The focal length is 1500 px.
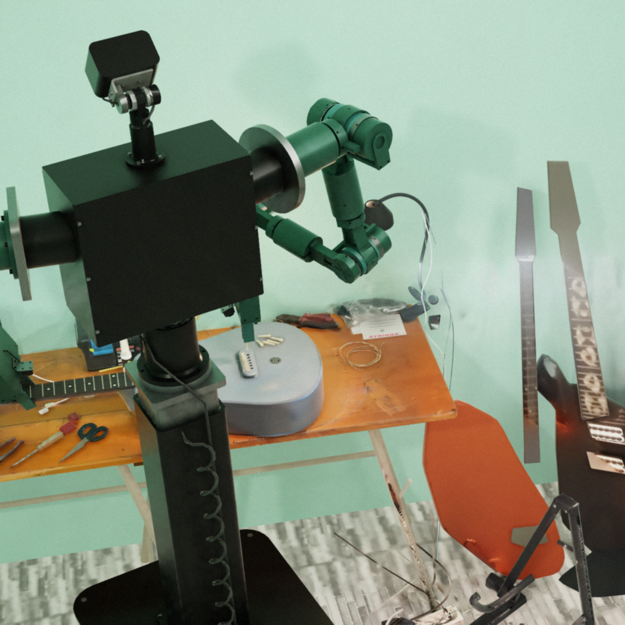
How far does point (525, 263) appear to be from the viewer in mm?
3492

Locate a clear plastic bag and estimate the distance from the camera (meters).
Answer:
(360,308), 3.602 meters

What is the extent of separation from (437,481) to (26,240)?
4.692ft

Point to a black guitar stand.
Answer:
(507, 601)

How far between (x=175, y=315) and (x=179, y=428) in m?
0.253

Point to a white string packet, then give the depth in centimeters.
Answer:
(392, 325), 358.8 centimeters

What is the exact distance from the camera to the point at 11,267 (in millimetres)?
2520

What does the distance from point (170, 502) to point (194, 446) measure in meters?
0.150

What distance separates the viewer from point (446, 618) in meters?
3.626

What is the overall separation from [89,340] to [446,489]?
3.001 ft

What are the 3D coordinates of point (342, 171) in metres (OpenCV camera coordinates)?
(0.057, -0.273, 2.902)

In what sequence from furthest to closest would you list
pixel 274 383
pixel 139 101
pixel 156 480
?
pixel 274 383 → pixel 156 480 → pixel 139 101

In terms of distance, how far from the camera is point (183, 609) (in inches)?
118.77

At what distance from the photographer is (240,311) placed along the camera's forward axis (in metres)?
3.200

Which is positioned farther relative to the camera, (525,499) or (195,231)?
(525,499)

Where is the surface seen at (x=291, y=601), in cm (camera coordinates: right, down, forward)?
(-4.4, 62.0, 322.0)

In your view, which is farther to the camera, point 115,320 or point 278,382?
point 278,382

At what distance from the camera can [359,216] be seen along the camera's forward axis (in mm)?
3006

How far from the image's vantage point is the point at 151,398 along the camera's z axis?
8.958 feet

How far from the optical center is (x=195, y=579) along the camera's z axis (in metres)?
2.976
